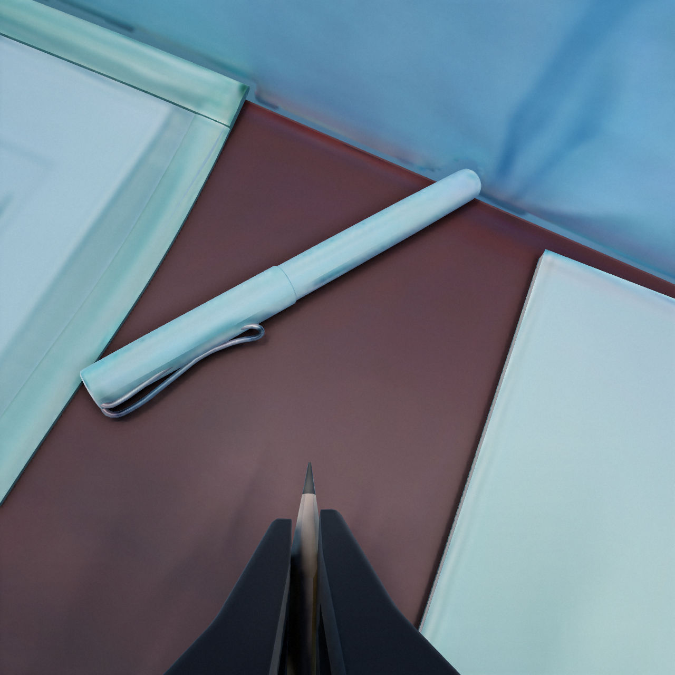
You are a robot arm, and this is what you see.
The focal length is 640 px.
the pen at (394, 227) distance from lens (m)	0.200
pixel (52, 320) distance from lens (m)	0.192
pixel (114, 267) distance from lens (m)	0.199
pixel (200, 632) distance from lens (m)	0.164
